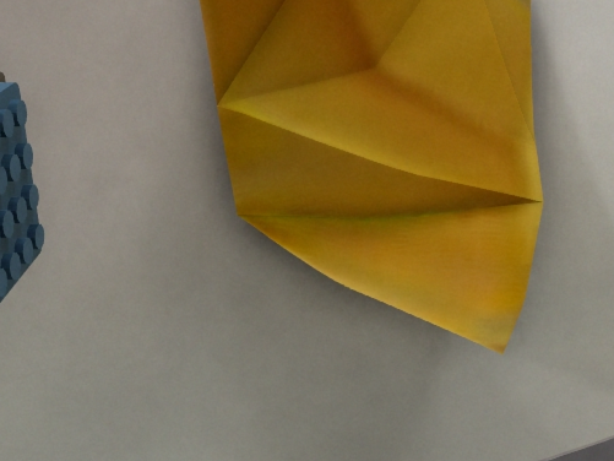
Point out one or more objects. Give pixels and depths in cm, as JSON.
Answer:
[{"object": "yellow folded paper", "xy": [382, 171], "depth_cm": 13.1}]

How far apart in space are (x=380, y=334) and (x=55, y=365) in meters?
0.065

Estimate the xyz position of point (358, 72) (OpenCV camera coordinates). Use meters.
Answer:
(0.009, -0.027, 0.143)

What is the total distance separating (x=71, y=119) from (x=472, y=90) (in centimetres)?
7.6

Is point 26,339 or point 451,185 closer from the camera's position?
point 451,185

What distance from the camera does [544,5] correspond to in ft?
0.505

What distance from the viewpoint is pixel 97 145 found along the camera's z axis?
16.2cm

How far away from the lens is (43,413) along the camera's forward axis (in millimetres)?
171

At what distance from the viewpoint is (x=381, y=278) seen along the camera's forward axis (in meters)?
0.130

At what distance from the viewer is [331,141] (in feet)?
0.434

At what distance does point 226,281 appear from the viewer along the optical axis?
0.165 m

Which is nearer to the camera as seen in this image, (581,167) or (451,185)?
(451,185)

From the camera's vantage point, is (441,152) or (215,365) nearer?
(441,152)

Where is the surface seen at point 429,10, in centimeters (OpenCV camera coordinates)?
(2.1, -3.8, 14.7)

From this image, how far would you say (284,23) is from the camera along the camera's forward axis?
0.140 metres

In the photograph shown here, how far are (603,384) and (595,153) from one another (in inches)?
1.78

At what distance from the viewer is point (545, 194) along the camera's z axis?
159mm

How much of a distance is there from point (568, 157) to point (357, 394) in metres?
0.061
